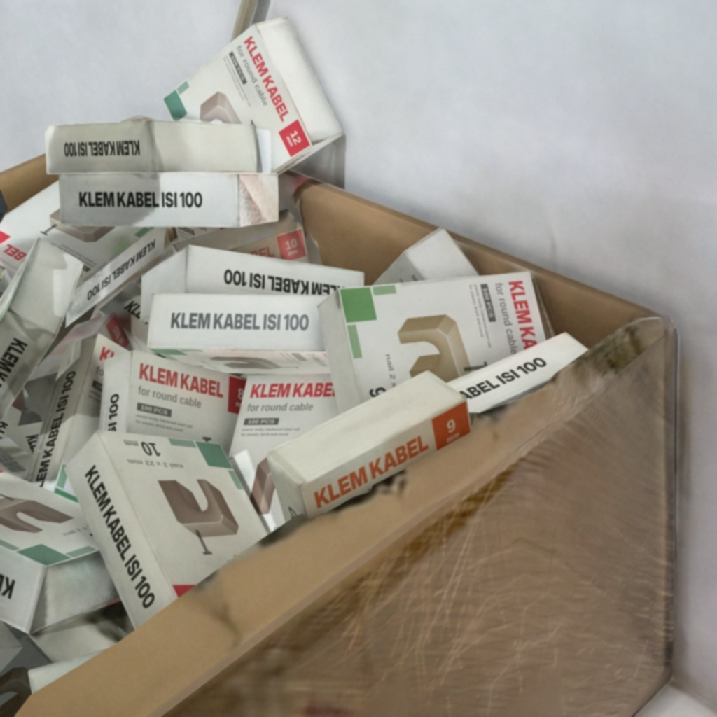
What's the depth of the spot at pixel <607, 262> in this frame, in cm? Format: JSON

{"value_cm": 48.3}

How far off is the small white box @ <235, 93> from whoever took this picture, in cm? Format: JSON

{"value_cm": 59.2}

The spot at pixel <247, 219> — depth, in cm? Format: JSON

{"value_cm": 55.1}

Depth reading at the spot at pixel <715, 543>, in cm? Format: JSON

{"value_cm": 50.9}

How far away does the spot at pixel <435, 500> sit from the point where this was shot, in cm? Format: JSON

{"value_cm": 39.3}

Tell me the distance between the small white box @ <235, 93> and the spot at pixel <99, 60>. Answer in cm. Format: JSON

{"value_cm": 21.9}

